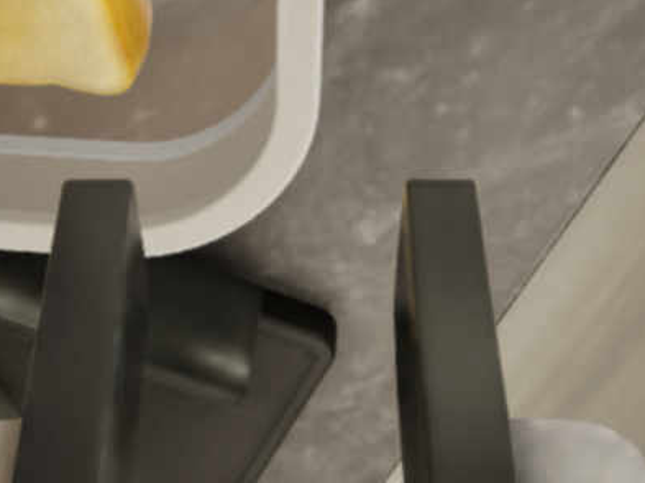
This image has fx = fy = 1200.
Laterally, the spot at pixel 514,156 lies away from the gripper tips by 5 cm to the right.
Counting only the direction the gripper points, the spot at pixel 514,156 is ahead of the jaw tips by 9 cm.
